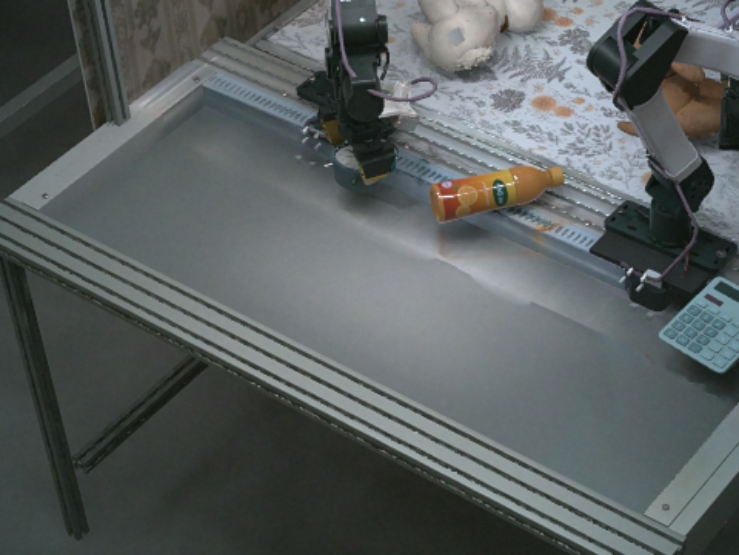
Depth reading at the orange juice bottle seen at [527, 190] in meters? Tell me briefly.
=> I'd say 3.12 meters.
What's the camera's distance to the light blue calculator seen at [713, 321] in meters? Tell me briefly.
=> About 2.91 meters from the camera.
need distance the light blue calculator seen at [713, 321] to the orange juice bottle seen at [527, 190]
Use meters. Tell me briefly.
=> Roughly 0.38 meters.
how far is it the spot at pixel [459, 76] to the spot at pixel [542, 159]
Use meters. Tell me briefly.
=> Best guess: 0.26 meters.
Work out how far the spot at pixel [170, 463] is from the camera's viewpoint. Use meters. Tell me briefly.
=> The depth is 3.85 meters.
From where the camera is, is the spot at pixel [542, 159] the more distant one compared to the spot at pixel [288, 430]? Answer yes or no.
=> No
